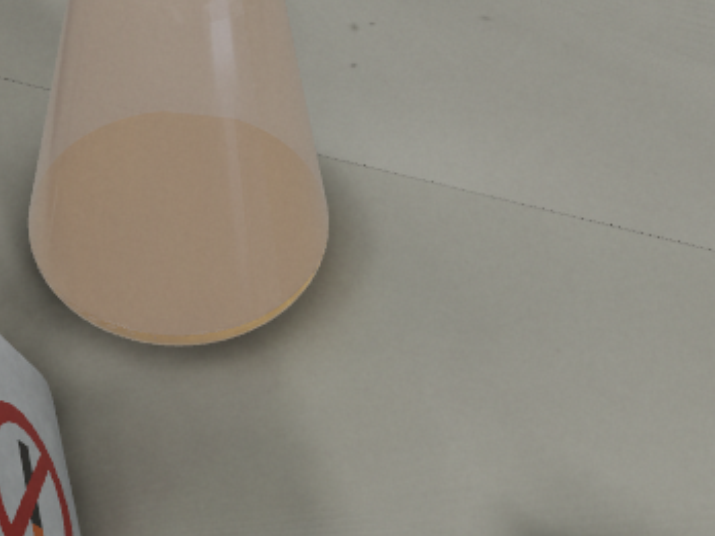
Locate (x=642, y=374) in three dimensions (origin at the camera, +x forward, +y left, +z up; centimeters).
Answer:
(27.1, -9.7, -3.7)

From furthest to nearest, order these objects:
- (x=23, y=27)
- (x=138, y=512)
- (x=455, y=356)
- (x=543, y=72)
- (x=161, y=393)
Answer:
(x=543, y=72), (x=23, y=27), (x=455, y=356), (x=161, y=393), (x=138, y=512)

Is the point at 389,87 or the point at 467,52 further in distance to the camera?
the point at 467,52

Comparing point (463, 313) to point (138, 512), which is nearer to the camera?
point (138, 512)

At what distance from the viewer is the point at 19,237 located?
26.0 centimetres

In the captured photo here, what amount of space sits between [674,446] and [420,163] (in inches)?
5.51

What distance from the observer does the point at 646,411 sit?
0.26 meters

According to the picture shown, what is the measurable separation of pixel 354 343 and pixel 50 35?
0.20 metres

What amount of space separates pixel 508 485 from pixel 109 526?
118 millimetres

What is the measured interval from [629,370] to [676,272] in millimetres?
55

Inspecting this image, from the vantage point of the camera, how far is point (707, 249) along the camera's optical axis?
313 mm

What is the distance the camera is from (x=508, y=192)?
1.031 feet

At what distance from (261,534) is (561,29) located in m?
0.29

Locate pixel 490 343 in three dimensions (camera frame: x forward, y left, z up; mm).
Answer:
(268, -45, -26)

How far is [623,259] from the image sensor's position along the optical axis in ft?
0.99

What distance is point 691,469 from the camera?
0.25 meters

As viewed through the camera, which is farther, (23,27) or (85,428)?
(23,27)

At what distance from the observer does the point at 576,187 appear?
1.057 feet

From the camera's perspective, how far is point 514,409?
10.00 inches

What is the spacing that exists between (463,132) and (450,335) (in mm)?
105

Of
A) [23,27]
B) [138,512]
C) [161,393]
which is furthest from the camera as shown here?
[23,27]

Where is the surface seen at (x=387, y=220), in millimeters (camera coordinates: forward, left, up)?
(294, -11, 18)

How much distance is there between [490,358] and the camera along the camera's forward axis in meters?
0.26
